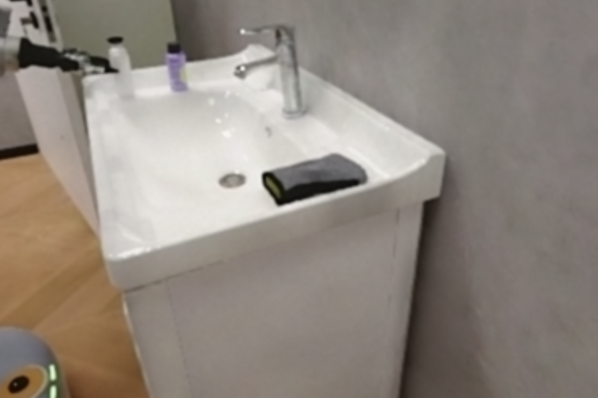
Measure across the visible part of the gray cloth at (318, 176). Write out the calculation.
Actual size: about 15.1 cm
Endpoints: (267, 190), (360, 165)
Apparent size = sqrt((360 - 267)^2 + (190 - 165)^2) = 96 px
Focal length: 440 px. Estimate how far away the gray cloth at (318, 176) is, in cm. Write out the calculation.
Depth = focal length * actual size / apparent size = 440 * 15.1 / 96 = 69.2 cm
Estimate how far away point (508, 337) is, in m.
0.634
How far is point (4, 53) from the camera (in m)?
0.917
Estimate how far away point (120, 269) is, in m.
0.500
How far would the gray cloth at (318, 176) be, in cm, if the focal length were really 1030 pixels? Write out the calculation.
Depth = focal length * actual size / apparent size = 1030 * 15.1 / 96 = 162.0 cm
